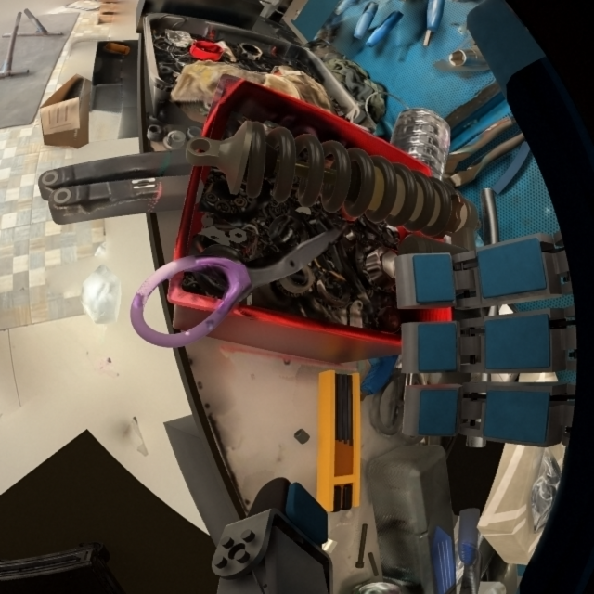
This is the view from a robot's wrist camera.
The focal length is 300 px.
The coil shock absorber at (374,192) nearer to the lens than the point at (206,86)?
yes

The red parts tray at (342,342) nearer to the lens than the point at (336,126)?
yes

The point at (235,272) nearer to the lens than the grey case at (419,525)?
yes

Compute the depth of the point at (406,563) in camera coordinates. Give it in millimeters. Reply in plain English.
The point at (406,563) is at a depth of 228 mm.

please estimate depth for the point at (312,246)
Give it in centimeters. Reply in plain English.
From where the picture was taken, the point at (312,246) is about 23.0 cm away.

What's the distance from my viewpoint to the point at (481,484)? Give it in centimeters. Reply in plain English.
Seen from the camera, the point at (481,484) lies at a depth of 29.3 cm.

